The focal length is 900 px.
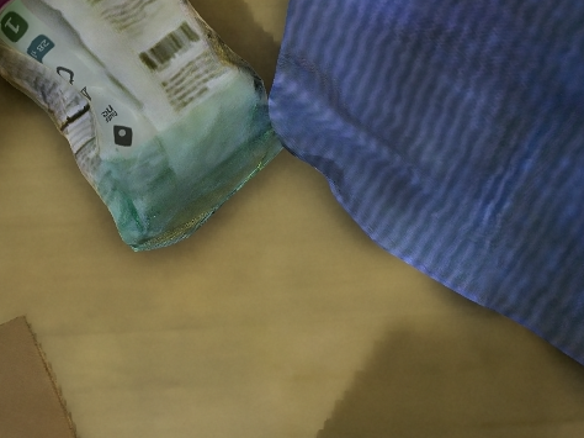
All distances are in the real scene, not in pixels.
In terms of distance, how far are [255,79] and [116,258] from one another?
9.5 centimetres

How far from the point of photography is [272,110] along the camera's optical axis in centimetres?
35.3

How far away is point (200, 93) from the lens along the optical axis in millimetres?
343

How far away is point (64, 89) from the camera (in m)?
0.364

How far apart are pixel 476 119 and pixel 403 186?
0.042 meters

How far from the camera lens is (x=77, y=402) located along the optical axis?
0.364m

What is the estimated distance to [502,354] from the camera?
1.242ft

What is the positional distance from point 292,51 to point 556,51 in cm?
10.6

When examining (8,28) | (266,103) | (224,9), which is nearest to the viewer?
(8,28)

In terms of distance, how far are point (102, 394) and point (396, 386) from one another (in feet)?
0.392

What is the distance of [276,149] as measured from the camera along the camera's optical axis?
368mm

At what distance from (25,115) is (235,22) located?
0.099m

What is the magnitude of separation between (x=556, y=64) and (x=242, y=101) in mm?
129

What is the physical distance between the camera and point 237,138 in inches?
14.06

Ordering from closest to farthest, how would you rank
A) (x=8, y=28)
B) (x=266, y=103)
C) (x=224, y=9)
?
(x=8, y=28) < (x=266, y=103) < (x=224, y=9)

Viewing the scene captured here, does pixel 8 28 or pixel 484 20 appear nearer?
pixel 8 28

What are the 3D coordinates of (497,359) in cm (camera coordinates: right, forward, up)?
(8.5, 37.8, -5.8)

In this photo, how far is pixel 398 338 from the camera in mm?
377

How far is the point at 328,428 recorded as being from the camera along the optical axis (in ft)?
1.210

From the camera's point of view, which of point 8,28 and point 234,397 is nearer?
point 8,28

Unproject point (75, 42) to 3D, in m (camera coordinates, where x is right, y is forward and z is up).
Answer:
(-0.081, 0.336, 0.066)

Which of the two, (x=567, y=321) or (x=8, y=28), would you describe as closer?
(x=8, y=28)

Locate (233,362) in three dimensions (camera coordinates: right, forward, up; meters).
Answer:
(-0.024, 0.371, -0.059)
